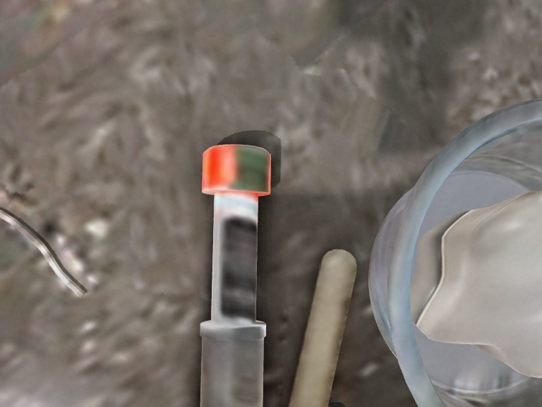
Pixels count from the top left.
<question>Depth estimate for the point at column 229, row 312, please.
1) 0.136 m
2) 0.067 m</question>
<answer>1)</answer>
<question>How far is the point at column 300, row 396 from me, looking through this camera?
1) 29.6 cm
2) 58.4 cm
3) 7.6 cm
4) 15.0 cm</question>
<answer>4)</answer>
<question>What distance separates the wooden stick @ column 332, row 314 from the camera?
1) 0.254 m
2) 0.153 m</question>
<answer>2)</answer>
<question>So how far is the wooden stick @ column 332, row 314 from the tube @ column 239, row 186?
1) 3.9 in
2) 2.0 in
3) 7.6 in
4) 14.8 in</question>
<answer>2)</answer>
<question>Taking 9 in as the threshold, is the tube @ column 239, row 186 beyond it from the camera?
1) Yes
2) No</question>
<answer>2)</answer>
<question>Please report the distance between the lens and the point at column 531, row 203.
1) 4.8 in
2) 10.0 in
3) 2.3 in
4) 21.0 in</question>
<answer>1)</answer>
